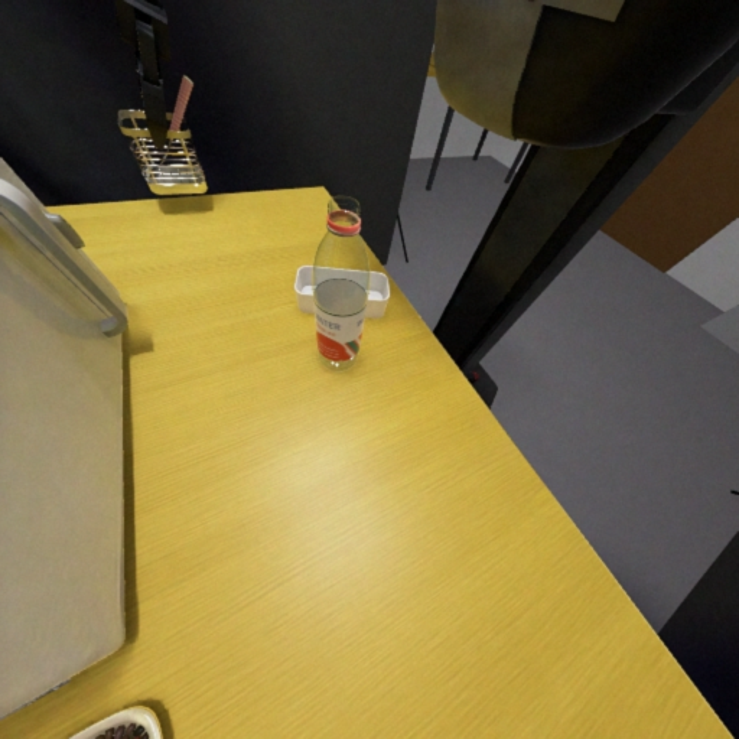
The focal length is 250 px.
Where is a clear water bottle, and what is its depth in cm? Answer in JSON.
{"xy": [341, 313], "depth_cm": 28.2}
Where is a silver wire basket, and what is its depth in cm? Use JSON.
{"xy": [184, 175], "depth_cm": 53.8}
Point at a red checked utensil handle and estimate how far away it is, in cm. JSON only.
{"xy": [184, 100], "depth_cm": 45.6}
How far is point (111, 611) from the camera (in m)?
0.203
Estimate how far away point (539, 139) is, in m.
0.229
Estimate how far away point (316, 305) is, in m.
0.288
